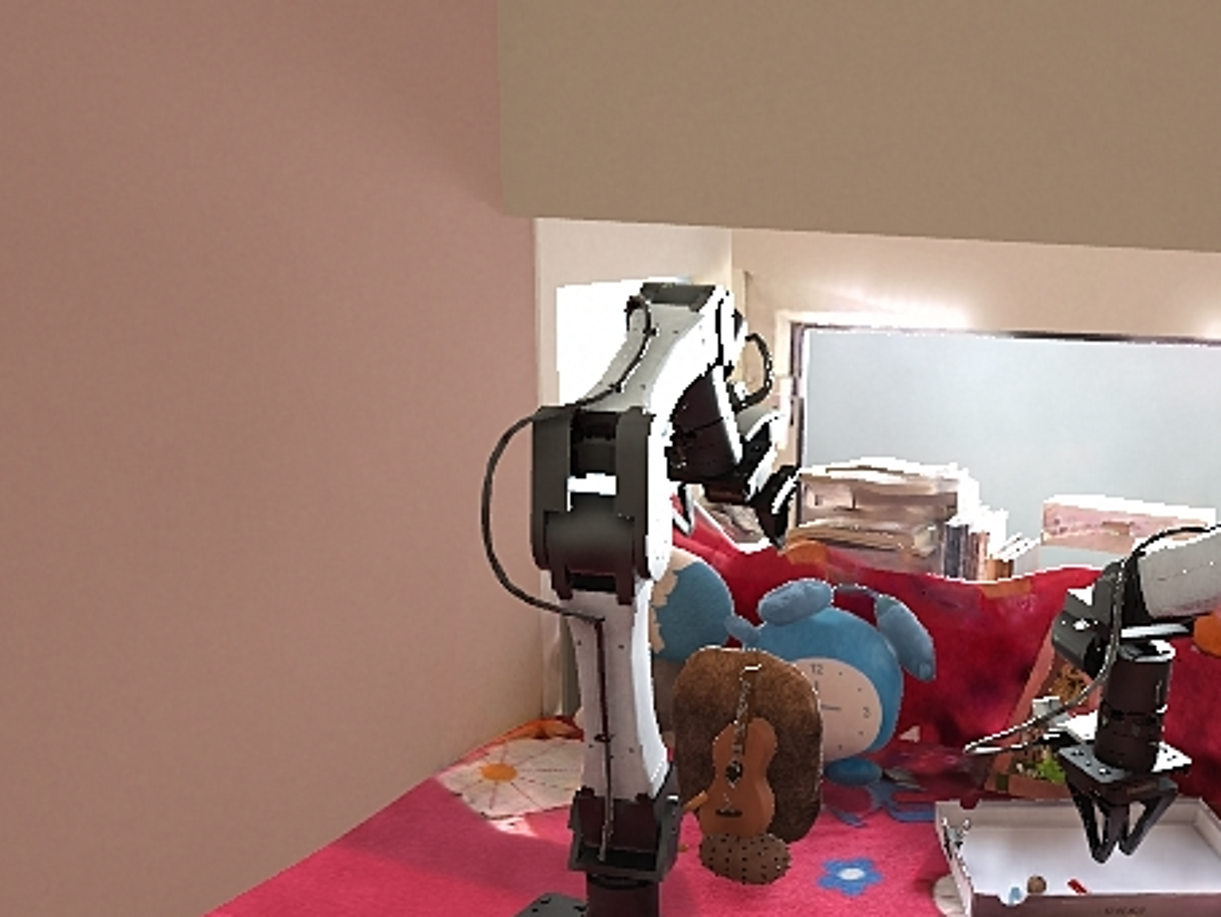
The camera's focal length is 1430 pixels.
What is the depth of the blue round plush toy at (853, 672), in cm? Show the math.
Real span: about 20.1 cm
Endpoints: (793, 581), (893, 731)
Span in pixels = sqrt((893 - 793)^2 + (731 - 581)^2) = 180 px
Distance = focal length * real span / span in pixels = 1430 * 20.1 / 180 = 159.7 cm
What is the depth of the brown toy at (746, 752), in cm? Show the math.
Real span: about 22.3 cm
Endpoints: (746, 650), (746, 884)
Span in pixels = 884 - 650 = 234 px
Distance = focal length * real span / span in pixels = 1430 * 22.3 / 234 = 136.3 cm
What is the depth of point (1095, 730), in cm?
125.2
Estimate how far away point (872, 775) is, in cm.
158.1
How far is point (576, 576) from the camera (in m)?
1.088
